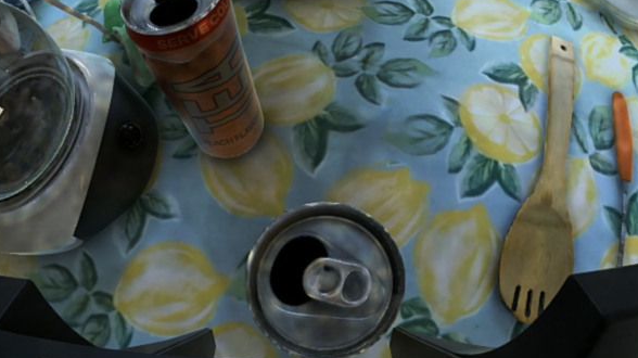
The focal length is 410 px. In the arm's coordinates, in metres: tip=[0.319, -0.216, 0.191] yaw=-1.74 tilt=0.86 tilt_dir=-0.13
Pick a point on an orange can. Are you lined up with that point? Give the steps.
Orange can: pixel (181, 26)
Going straight down, the gripper lands at: (310, 332)
Error right in the picture ≈ -0.052 m
Error up in the picture ≈ 0.131 m
Picture right, in the arm's axes = (cos(yaw), sin(yaw)) = (cos(-1.74), sin(-1.74)) = (-0.168, -0.986)
Picture up, in the arm's axes = (-sin(yaw), cos(yaw)) = (0.986, -0.168)
Move = error right × picture right + error up × picture up = -0.052 × (-0.168, -0.986) + 0.131 × (0.986, -0.168) = (0.138, 0.029) m
Target = tip + move = (0.319, -0.216) + (0.138, 0.029) = (0.457, -0.187) m
Distance to move = √(0.138² + 0.029²) = 0.141 m
Lined up (within 0.02 m)? 0.141 ≥ 0.02, so no
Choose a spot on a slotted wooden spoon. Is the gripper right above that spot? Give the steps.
Slotted wooden spoon: pixel (546, 225)
Going straight down, the gripper lands at: (310, 332)
Error right in the picture ≈ 0.185 m
Error up in the picture ≈ 0.067 m
Picture right, in the arm's axes = (cos(yaw), sin(yaw)) = (cos(-1.74), sin(-1.74)) = (-0.168, -0.986)
Picture up, in the arm's axes = (-sin(yaw), cos(yaw)) = (0.986, -0.168)
Move = error right × picture right + error up × picture up = 0.185 × (-0.168, -0.986) + 0.067 × (0.986, -0.168) = (0.035, -0.194) m
Target = tip + move = (0.319, -0.216) + (0.035, -0.194) = (0.354, -0.410) m
Distance to move = √(0.035² + (-0.194)²) = 0.197 m
Lined up (within 0.02 m)? 0.197 ≥ 0.02, so no
